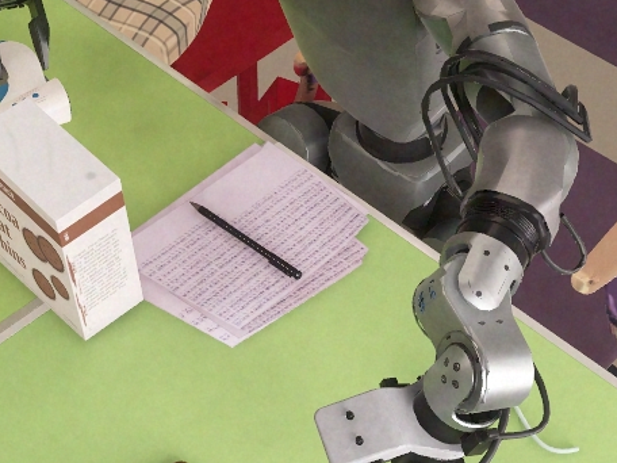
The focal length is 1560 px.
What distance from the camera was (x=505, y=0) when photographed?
124.1 cm

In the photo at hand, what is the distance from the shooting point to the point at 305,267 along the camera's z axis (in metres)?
1.489

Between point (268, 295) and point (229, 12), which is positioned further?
point (229, 12)

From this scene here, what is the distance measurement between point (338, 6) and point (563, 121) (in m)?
0.268

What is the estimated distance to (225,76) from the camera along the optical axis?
6.886 ft

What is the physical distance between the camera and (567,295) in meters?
1.895

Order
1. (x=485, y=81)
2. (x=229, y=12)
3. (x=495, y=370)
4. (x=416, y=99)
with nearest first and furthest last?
(x=495, y=370) → (x=485, y=81) → (x=416, y=99) → (x=229, y=12)

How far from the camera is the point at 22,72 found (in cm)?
155.7

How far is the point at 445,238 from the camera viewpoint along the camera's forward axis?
159.1cm

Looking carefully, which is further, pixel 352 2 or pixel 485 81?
pixel 352 2

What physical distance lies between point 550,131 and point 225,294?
16.74 inches

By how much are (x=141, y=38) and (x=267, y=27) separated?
0.197m

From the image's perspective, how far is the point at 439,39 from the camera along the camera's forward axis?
1282 millimetres

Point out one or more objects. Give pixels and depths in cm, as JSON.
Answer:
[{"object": "black pen", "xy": [206, 213], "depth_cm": 152.6}, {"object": "white box", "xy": [76, 236], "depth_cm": 133.2}, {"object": "written paper sheets", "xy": [207, 275], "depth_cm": 148.2}]

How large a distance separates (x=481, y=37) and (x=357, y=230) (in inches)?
13.56

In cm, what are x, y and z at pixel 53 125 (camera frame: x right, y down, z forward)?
(-22.5, -9.4, 137.4)

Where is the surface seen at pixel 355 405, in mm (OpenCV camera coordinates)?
(33, 122, 1095)

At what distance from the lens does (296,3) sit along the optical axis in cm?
139.8
